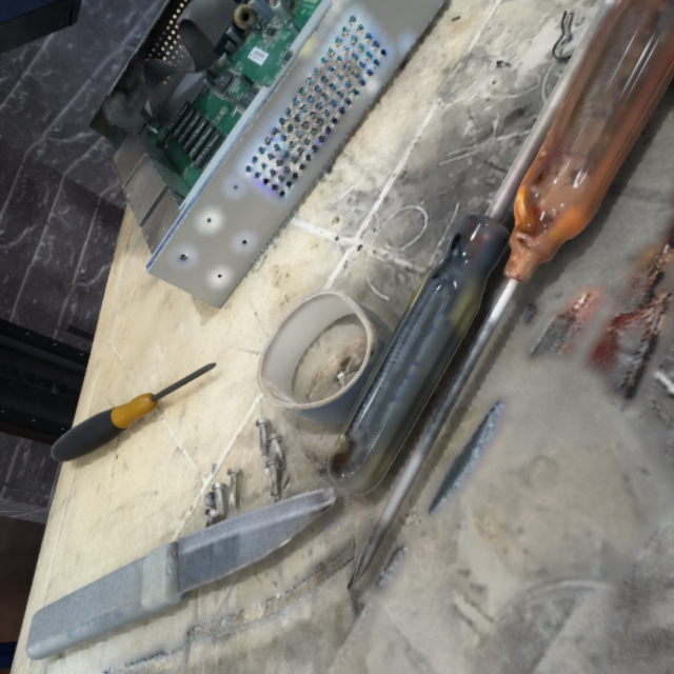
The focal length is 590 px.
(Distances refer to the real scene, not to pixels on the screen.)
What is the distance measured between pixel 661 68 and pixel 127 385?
0.950ft

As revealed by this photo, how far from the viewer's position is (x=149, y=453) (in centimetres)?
28.6

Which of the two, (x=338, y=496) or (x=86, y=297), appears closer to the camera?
(x=338, y=496)

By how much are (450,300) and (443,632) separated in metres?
0.087

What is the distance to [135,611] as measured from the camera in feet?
0.728

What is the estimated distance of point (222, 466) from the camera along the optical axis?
24.0 centimetres

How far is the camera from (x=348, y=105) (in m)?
0.267

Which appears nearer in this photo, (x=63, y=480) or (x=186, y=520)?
(x=186, y=520)

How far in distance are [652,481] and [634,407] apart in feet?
0.058

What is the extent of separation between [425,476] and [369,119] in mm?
175

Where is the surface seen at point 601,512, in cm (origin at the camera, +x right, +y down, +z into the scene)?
(6.0, 3.9, 13.2)

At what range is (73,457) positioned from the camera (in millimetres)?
321

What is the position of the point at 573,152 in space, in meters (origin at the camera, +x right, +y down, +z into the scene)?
(0.062, -0.048, 0.153)

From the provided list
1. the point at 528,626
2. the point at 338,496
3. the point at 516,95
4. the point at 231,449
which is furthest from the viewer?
the point at 231,449

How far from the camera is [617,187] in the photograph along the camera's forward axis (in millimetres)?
164

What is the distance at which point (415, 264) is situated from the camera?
8.29 inches

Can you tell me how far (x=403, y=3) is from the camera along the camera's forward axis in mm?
254
